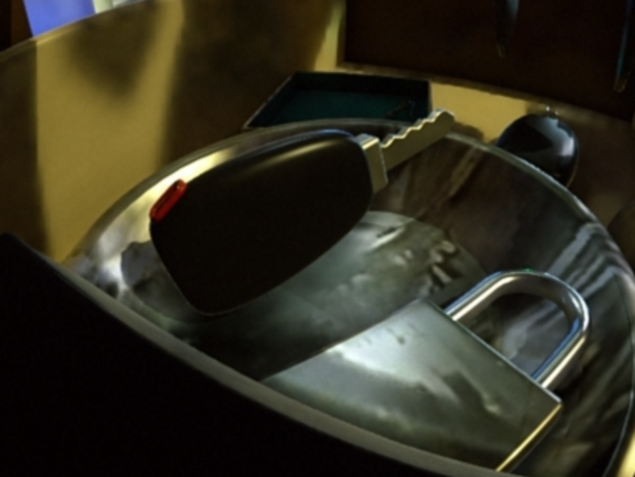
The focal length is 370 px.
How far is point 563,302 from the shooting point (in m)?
0.068

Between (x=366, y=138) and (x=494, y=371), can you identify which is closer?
(x=494, y=371)

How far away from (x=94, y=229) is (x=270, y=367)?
5.4 centimetres

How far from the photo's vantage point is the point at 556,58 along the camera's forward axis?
0.166 metres

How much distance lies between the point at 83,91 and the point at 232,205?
67 mm

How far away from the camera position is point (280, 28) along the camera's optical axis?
0.526 feet

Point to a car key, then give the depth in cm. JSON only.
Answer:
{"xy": [303, 184], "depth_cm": 7.6}

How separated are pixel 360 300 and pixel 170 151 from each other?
0.094m

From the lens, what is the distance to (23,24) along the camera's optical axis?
78mm

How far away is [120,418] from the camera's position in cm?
2.5

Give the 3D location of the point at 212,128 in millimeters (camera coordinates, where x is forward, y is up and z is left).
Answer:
(148, 47, 45)

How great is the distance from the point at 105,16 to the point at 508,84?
21.4 centimetres

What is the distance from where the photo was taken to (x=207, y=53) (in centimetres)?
12.7

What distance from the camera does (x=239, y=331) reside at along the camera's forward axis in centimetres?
8.1

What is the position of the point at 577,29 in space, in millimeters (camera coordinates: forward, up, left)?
(149, 112, -150)

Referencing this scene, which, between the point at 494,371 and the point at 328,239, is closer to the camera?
the point at 494,371

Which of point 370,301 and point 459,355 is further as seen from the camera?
point 370,301

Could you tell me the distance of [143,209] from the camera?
0.294 feet
